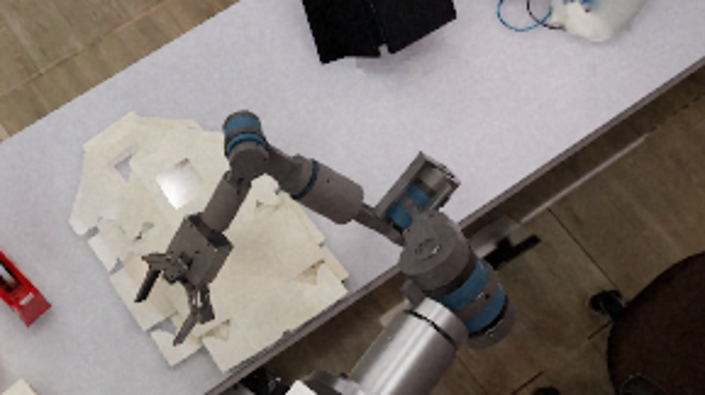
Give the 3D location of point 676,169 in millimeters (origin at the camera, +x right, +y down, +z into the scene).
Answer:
(932, -79, 3021)

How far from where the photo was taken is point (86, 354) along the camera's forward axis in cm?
174.7

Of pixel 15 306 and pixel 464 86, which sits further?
pixel 464 86

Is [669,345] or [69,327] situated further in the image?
[669,345]

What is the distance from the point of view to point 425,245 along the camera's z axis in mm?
1254

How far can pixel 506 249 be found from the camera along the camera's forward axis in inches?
111.95

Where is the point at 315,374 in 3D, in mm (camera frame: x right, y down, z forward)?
(-45, 215, 1187)

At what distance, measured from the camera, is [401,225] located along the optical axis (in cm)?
157.7

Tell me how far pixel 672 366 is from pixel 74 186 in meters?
1.371

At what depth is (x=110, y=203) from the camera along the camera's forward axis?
184.3 cm

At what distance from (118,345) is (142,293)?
0.222 meters

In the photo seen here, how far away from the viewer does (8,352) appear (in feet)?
5.665

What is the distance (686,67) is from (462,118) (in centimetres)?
48.3

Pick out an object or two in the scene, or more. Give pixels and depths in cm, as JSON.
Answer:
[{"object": "loose box blank", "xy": [98, 174], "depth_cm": 186.0}]

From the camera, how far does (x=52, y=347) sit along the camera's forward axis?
68.58 inches

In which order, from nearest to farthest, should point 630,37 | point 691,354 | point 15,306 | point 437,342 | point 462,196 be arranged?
point 437,342, point 15,306, point 462,196, point 630,37, point 691,354

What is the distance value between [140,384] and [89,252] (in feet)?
0.896

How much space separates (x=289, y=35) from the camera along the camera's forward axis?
2038 mm
